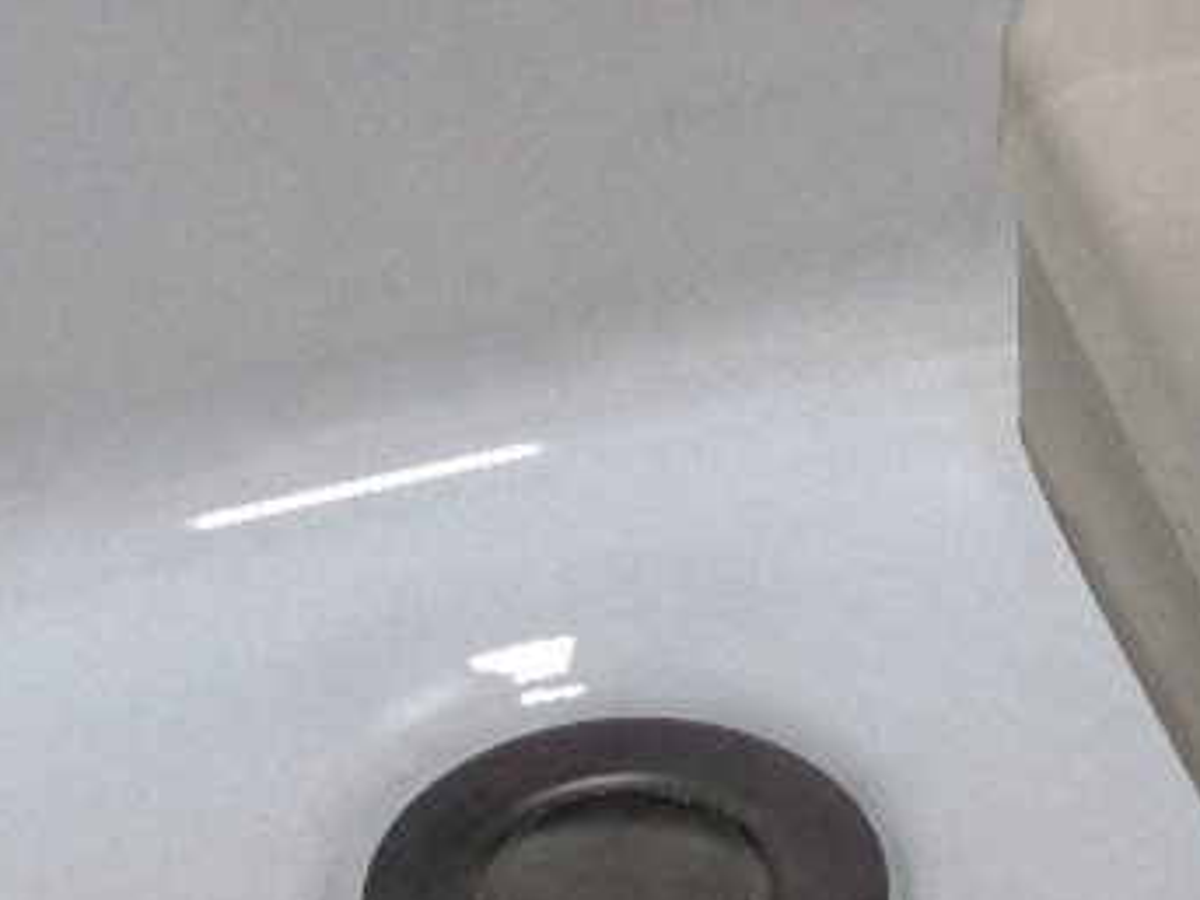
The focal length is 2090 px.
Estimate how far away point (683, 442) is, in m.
0.300
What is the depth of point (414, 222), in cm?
28.8
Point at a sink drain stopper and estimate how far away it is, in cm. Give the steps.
Pixel: (558, 880)
Endpoints: (490, 887), (751, 887)
Size in pixels = 751 - 490 = 261 px
Physical size: about 3.1 cm
Distance = focal length * physical size / size in pixels = 2090 * 3.1 / 261 = 24.8 cm
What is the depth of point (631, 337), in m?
0.301
